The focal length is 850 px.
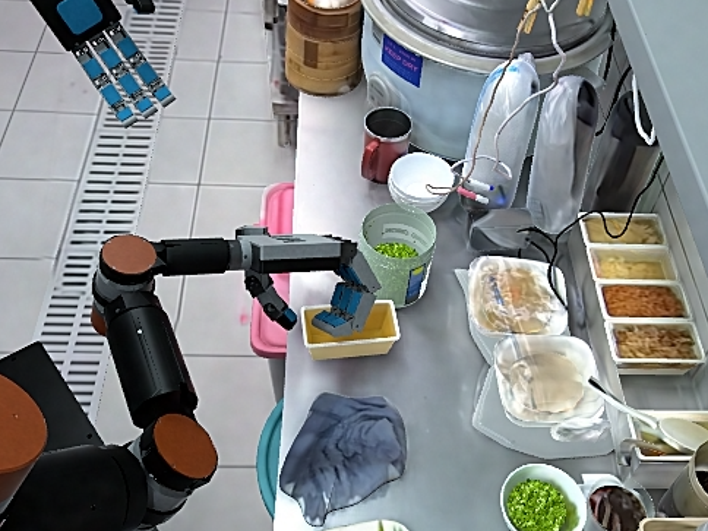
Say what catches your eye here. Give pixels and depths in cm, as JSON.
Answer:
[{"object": "blue grey cloth", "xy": [353, 461], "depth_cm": 113.7}]

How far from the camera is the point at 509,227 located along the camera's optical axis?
1.382 m

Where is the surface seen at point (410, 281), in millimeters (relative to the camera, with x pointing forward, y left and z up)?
(1288, -86, -23)

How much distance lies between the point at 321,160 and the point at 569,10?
0.500 m

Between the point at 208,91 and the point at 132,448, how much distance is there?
2082 mm

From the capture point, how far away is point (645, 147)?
131.3 cm

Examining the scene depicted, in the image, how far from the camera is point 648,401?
48.41 inches

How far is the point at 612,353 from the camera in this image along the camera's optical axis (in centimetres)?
121.1

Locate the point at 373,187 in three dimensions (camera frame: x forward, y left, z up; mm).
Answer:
(1504, -36, 138)

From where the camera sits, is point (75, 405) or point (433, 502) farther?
point (75, 405)

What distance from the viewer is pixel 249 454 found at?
80.27 inches

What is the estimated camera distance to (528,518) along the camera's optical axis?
1086mm

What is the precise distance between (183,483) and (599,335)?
661mm

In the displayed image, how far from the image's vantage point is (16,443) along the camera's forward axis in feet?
2.245

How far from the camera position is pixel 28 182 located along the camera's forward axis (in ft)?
8.395

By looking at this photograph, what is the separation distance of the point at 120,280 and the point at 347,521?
42.3 cm

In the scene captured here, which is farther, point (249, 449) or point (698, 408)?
point (249, 449)
